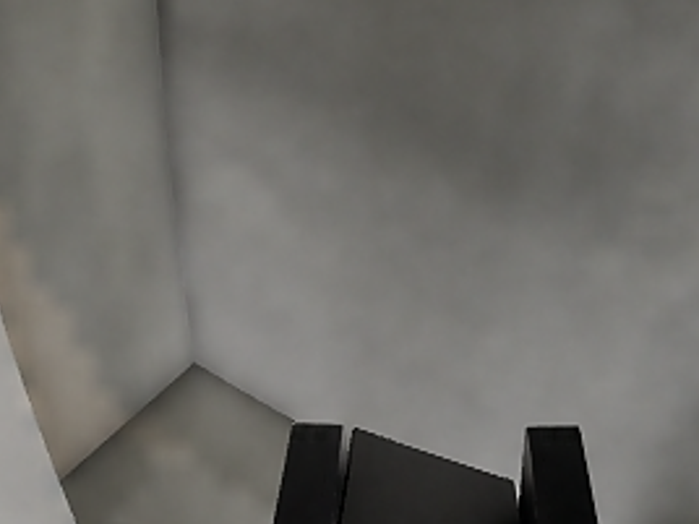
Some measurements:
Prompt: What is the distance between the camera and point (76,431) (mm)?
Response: 349 mm

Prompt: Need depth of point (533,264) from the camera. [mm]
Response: 255 mm

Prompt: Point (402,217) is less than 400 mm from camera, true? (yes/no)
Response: Yes

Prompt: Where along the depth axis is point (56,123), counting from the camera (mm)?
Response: 275 mm

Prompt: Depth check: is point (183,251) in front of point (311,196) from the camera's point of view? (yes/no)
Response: No

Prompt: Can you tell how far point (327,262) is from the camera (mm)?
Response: 310 mm

